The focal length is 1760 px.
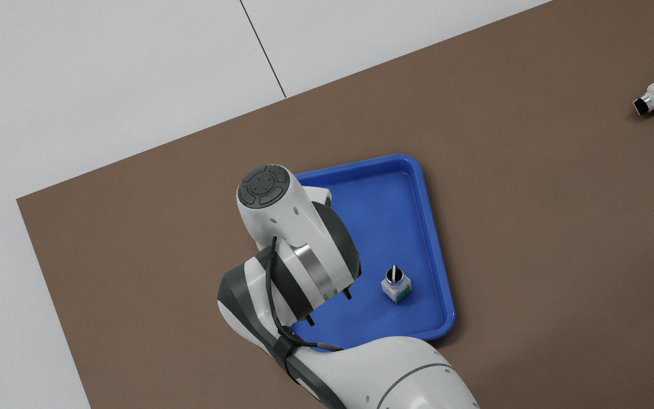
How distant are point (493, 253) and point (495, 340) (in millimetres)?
149

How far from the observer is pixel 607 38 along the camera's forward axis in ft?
9.57

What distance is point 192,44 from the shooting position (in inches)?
118.29

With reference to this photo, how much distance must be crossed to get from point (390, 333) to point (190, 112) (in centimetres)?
53.6

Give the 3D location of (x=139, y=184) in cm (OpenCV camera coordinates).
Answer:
(-30.7, -3.3, 287.7)

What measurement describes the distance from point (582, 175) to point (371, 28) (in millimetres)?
454

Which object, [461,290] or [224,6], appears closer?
[461,290]

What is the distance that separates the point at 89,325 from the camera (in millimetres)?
2761

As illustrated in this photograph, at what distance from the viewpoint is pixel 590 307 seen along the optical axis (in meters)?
2.68

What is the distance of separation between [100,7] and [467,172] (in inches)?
28.59

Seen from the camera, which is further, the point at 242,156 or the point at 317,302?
the point at 242,156

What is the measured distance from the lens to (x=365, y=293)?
2734 millimetres

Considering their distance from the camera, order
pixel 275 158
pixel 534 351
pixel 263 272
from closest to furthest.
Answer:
pixel 263 272 → pixel 534 351 → pixel 275 158

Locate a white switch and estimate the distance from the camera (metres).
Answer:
(393, 288), 2.685 metres

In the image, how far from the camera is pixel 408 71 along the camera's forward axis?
2928mm

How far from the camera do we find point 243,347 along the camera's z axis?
2714 mm

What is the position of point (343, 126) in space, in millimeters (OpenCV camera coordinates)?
(27, -128, 2889)

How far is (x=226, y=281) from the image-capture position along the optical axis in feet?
7.03
